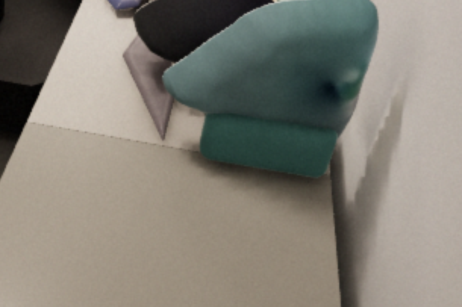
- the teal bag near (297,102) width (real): 0.33m
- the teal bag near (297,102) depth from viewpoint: 1.41m
